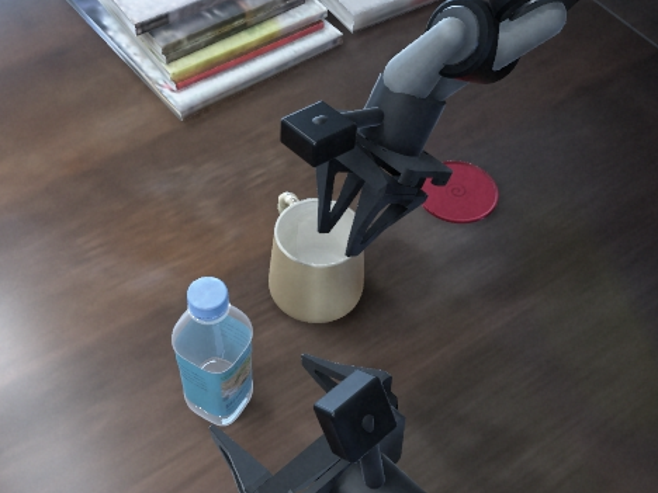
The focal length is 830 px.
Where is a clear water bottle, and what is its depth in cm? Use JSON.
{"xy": [213, 360], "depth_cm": 64.1}
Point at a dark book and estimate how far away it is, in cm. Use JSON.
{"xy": [198, 44], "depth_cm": 97.9}
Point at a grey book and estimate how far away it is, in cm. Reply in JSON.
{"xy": [243, 7], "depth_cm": 99.3}
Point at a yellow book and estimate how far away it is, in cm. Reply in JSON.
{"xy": [283, 24], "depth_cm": 101.3}
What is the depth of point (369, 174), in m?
0.651
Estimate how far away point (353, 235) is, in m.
0.687
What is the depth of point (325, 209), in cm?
71.0
